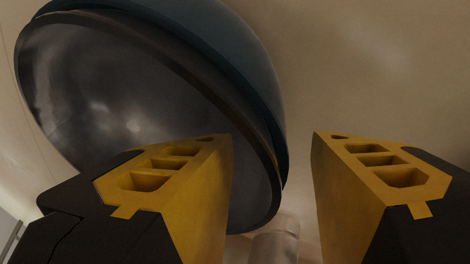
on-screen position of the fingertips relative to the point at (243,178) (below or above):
above
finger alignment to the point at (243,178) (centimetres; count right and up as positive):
[-1.3, -2.3]
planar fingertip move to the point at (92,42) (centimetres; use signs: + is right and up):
[-7.2, +4.1]
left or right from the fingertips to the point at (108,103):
left
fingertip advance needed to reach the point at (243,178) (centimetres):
0.8
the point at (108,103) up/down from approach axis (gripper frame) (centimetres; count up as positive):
+0.5
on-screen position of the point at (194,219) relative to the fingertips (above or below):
below
